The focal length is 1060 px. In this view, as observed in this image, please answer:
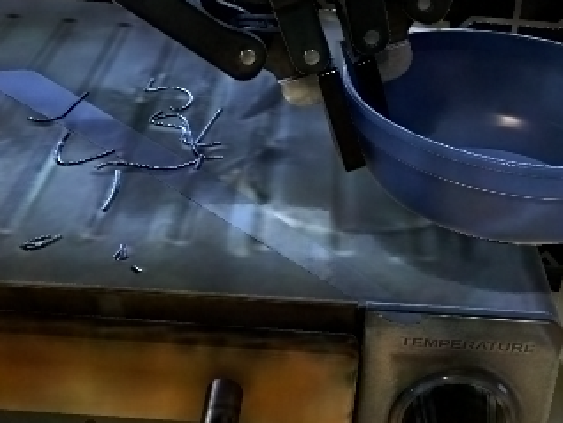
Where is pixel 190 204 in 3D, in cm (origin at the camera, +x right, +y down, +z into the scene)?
(-3.5, -0.3, 41.2)

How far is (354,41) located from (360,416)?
0.135m

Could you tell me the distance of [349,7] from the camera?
312 millimetres

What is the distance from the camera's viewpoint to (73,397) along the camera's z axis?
358 mm

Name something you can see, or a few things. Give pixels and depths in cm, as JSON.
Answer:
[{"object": "blue bowl", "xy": [485, 144], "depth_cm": 39.9}]

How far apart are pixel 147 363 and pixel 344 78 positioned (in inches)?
4.42

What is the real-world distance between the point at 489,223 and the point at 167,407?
124mm

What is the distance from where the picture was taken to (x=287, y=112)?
19.43 inches

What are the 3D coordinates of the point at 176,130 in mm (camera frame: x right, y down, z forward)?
(-46, -36, 469)

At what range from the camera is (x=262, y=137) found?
46.7 centimetres

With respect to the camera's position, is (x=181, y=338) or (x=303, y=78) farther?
(x=181, y=338)

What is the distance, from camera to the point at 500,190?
1.005ft

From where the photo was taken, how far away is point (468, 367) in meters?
0.360

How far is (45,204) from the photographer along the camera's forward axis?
40.5 centimetres

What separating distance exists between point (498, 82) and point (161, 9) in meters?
0.153

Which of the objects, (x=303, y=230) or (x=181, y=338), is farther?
(x=303, y=230)

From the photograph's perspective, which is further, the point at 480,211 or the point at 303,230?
the point at 303,230

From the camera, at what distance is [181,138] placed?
0.460m
